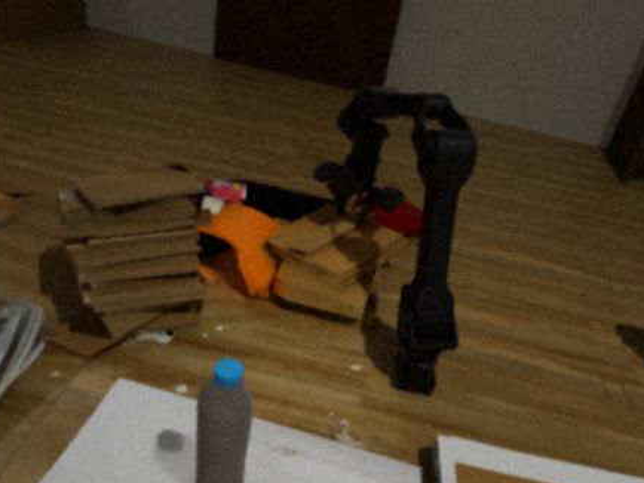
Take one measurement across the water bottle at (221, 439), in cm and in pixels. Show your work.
Real size ≈ 6.1 cm
Opposite edges: (196, 439), (249, 439)
Apparent size = 249 − 196 = 53 px
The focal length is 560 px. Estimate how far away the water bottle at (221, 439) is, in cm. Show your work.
Distance from the camera = focal length × real size / apparent size = 560 × 6.1 / 53 = 64.5 cm
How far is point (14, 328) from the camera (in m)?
0.854
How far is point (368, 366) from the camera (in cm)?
96.4
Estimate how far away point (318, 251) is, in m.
1.073
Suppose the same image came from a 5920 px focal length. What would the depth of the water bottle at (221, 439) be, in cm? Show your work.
Distance from the camera = focal length × real size / apparent size = 5920 × 6.1 / 53 = 681.4 cm
